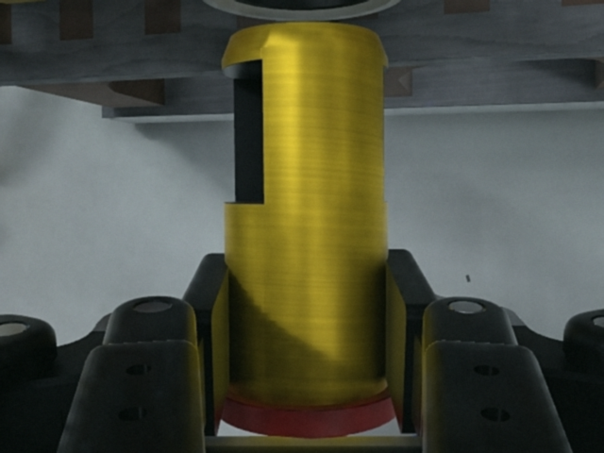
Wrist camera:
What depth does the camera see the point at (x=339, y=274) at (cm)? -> Maybe 12 centimetres.
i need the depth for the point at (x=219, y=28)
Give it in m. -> Looks like 0.17 metres.
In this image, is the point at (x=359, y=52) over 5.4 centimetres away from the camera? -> Yes
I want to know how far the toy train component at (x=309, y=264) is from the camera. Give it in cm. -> The camera is 12 centimetres from the toy train component at (x=309, y=264).
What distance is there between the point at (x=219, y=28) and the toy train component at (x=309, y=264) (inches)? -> Roughly 3 inches in a straight line.
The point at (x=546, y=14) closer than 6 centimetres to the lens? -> No
